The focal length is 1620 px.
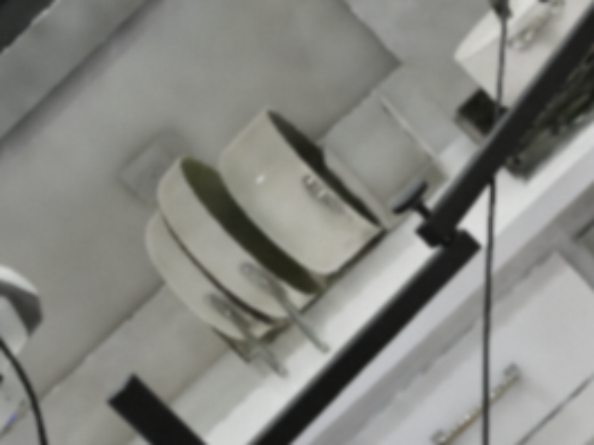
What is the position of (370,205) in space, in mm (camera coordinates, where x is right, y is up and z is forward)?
(114, 26, 2532)

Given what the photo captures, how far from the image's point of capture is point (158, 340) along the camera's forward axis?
2.733m

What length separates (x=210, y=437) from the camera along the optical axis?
2.368 metres

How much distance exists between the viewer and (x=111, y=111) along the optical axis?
267.9 centimetres

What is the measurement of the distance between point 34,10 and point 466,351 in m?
0.708

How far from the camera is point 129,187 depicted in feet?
8.871

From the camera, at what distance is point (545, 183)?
2.076 metres

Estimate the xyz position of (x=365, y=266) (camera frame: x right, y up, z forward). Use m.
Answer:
(0.105, -0.067, 2.468)

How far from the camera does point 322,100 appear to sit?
269.0 centimetres

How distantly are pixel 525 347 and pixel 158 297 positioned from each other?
0.803 m

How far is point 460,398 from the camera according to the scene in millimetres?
2126

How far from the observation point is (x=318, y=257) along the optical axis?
2457 millimetres

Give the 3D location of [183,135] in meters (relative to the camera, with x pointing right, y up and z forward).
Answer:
(-0.187, 0.143, 2.692)

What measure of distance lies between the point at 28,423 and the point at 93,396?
11.8 centimetres

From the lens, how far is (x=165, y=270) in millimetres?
2475
